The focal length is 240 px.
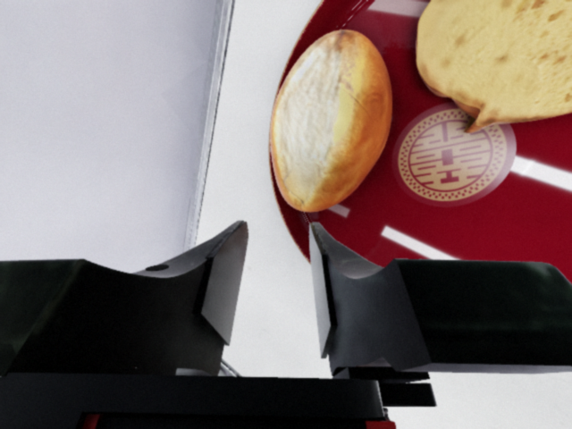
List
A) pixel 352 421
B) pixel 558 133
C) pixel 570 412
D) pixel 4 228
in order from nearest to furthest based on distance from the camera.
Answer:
pixel 352 421 → pixel 558 133 → pixel 570 412 → pixel 4 228

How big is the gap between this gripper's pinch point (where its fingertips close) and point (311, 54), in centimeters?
12.3

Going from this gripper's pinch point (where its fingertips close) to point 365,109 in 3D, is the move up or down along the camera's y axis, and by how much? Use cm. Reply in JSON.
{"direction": "up", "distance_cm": 7.2}

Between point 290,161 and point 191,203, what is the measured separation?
27.6 centimetres

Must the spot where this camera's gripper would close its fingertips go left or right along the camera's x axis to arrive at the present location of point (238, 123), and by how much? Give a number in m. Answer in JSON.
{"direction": "left", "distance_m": 0.050}

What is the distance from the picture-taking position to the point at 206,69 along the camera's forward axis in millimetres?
335

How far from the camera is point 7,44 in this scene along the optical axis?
183 millimetres

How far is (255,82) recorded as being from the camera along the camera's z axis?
0.258 meters

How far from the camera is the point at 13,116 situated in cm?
20.3

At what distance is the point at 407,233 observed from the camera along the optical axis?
21.8cm

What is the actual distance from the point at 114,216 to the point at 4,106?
15.3cm

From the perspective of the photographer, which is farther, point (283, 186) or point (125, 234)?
point (125, 234)

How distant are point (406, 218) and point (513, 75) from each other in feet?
0.379

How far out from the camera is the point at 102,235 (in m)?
0.317

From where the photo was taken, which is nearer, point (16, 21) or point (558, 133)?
point (558, 133)

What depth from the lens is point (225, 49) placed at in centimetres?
28.1

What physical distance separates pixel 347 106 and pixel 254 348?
1.217 ft

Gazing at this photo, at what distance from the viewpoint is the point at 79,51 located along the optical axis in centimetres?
21.8

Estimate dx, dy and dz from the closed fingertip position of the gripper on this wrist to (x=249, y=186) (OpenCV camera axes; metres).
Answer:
(-0.039, -0.037, 0.159)

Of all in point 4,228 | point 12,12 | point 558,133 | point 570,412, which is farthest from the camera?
point 4,228

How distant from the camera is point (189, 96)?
331 mm

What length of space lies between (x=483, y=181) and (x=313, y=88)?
145 millimetres

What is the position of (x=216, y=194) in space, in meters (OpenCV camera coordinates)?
(-0.095, -0.028, 0.330)

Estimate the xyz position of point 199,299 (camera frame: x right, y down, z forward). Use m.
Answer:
(-0.027, 0.027, 0.076)

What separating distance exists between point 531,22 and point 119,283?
224mm

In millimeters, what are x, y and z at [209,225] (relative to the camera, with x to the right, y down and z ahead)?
(-112, 16, 354)

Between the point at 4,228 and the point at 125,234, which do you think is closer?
the point at 4,228
